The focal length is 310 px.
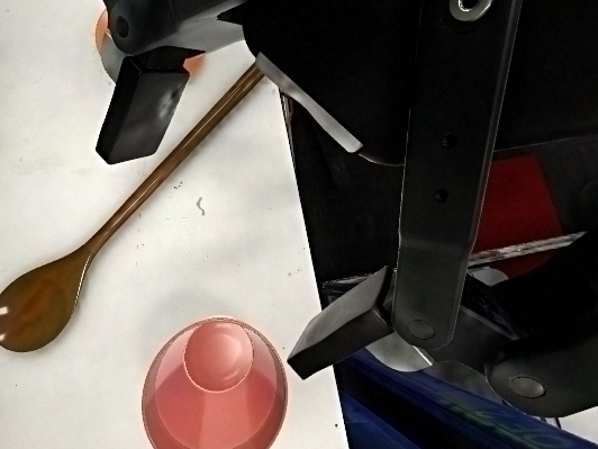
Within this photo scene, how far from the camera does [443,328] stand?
68 mm

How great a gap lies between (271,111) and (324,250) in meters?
0.94

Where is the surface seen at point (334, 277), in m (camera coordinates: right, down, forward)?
(0.118, 0.191, 1.191)

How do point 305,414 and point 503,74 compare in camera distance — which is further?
point 305,414

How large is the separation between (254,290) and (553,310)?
203mm

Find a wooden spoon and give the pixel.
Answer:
(52, 303)

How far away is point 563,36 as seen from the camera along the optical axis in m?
0.05

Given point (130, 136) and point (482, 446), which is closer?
point (130, 136)

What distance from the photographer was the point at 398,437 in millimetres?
413

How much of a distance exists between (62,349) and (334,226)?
1057 mm

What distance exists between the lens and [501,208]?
141.7 centimetres

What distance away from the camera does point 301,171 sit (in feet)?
4.01

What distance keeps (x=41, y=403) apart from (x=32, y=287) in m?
0.08

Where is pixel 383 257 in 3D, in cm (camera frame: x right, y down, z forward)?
(31.1, 11.9, 125.3)

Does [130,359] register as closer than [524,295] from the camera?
No

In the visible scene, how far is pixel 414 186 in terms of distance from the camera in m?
0.06

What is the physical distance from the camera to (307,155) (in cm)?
123.9

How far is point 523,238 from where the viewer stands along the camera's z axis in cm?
141.9

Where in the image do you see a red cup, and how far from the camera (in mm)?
[232, 402], 219 mm
